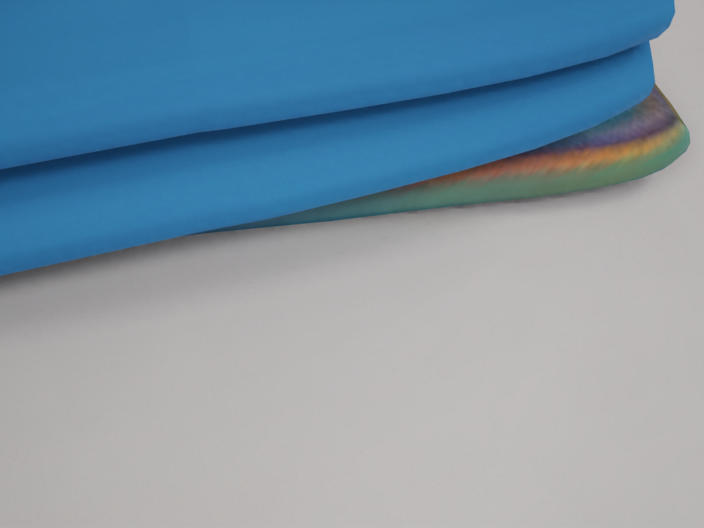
Of point (x=30, y=266) and point (x=543, y=106), the lower depth value goes to point (x=30, y=266).
The distance of point (x=14, y=115) from point (x=543, y=106) is about 3.8 in.
The depth of point (x=599, y=156) exceeds that of point (x=9, y=231) by 2.2 in.
In the real scene, point (x=8, y=35) and point (x=468, y=86) are separated by 3.1 in, point to point.
Point (x=468, y=86) and point (x=14, y=115) differ in depth, and the closer of them is point (x=14, y=115).
Going straight from point (x=599, y=156) to point (x=30, y=266) covers 5.0 in.
